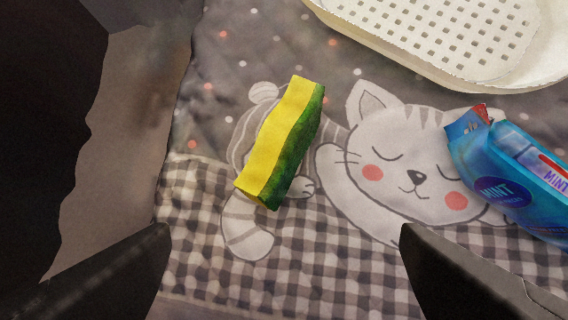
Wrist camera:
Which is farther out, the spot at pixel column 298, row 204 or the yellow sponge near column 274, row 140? spot at pixel column 298, row 204
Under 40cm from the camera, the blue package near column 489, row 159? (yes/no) Yes.
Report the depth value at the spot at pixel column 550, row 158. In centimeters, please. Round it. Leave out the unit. 20
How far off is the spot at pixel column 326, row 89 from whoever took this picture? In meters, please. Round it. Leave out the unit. 0.31
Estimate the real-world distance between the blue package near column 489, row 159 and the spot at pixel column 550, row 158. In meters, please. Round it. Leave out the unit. 0.03
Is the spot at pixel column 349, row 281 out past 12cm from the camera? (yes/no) Yes.
